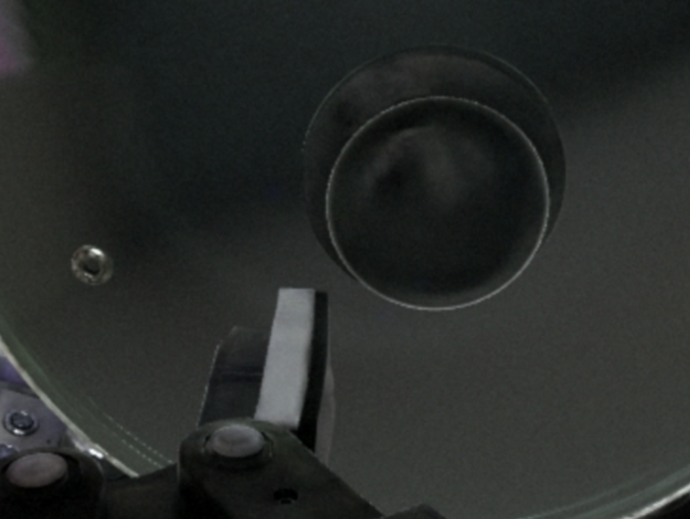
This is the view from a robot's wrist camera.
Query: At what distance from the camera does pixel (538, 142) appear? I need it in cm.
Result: Roughly 25.5 cm from the viewpoint.
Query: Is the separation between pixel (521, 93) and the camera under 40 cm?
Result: Yep
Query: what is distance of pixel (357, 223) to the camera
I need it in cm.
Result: 24.2 cm or so.
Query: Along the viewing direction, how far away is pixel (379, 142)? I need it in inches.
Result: It's about 9.4 in away.
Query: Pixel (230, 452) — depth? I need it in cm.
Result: Pixel (230, 452) sits about 11.1 cm away.
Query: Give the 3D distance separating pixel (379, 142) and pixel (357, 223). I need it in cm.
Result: Somewhere around 1.8 cm.
